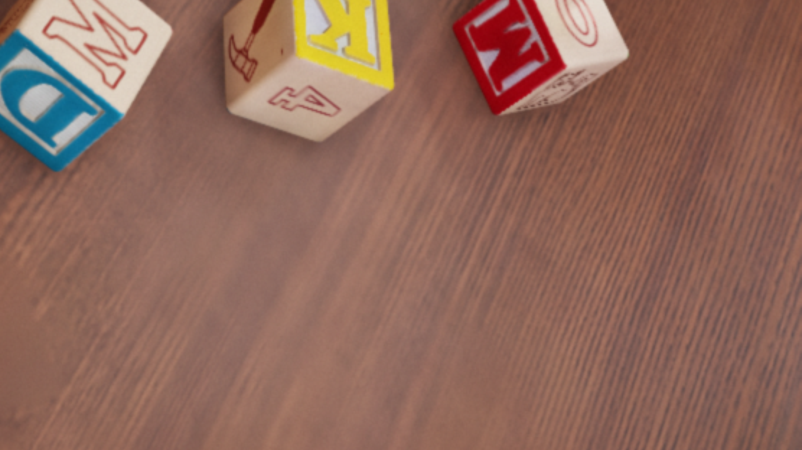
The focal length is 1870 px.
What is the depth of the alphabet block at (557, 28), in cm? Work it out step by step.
Actual size ≈ 4.2 cm
Endpoints: (471, 70), (606, 5)
Size in pixels = sqrt((606 - 471)^2 + (70 - 5)^2) = 150 px
Depth = focal length * actual size / size in pixels = 1870 * 4.2 / 150 = 52.4 cm
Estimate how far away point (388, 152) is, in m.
0.492
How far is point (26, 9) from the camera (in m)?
0.399
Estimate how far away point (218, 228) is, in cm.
44.4
